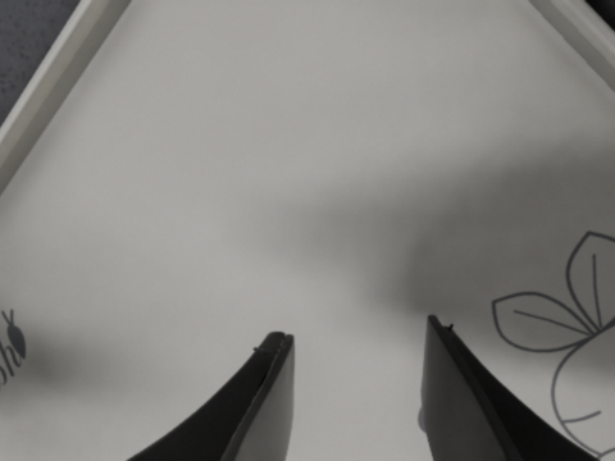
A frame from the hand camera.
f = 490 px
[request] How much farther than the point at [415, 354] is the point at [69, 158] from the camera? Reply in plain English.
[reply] Approximately 3.9 cm.
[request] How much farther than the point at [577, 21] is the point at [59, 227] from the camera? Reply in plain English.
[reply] Approximately 9.2 cm.
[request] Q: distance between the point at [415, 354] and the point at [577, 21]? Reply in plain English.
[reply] I get 10.7 cm.
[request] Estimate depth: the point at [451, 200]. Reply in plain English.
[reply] Depth: 14.6 cm.
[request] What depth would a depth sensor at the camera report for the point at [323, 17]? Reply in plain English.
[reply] The camera is 15.1 cm from the point at [323, 17].
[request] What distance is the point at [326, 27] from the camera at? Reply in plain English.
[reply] Close to 15.1 cm.
